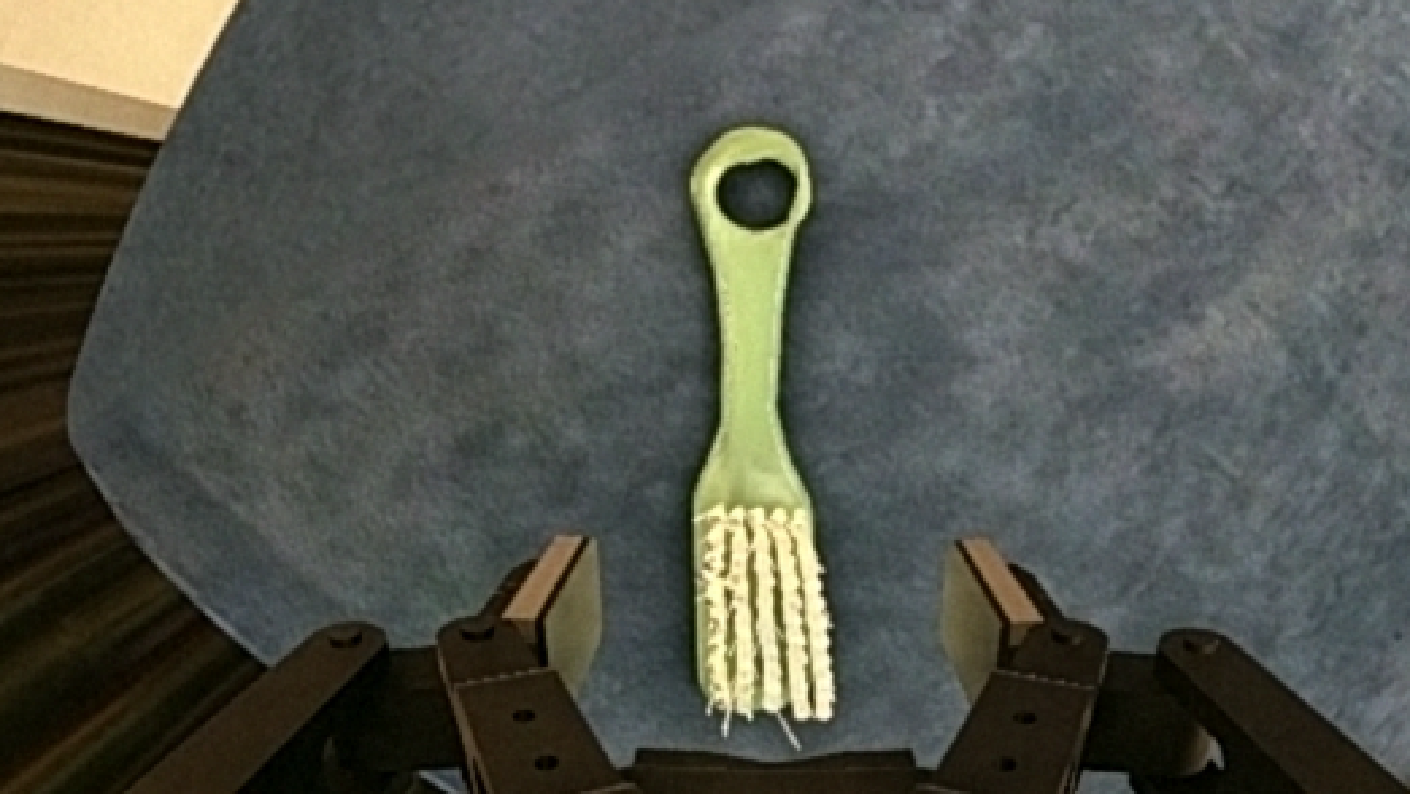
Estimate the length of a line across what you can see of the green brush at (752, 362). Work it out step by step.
Physical size ~ 15.3 cm
Opposite edges: (742, 126), (767, 709)
Size in the image = sqrt((767 - 742)**2 + (709 - 126)**2) = 584 px
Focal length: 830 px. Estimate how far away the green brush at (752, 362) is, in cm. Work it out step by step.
Depth = focal length * physical size / size in the image = 830 * 15.3 / 584 = 21.7 cm
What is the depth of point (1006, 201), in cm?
21.2
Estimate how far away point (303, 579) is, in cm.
21.7
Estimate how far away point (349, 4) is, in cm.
19.7
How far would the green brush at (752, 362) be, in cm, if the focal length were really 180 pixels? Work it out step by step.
Depth = focal length * physical size / size in the image = 180 * 15.3 / 584 = 4.7 cm
